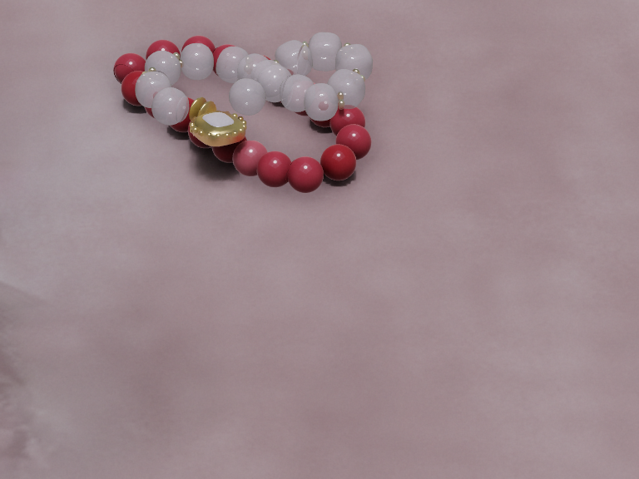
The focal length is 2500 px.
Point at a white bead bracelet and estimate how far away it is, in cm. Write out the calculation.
Location: (293, 56)
Edges: (219, 76), (368, 76)
Size in pixels = 368 − 219 = 149 px
Physical size ≈ 4.4 cm
Depth = focal length × physical size / size in pixels = 2500 × 4.4 / 149 = 73.8 cm
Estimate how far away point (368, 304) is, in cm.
66.7
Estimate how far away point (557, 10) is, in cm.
75.8
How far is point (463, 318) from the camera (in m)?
0.66
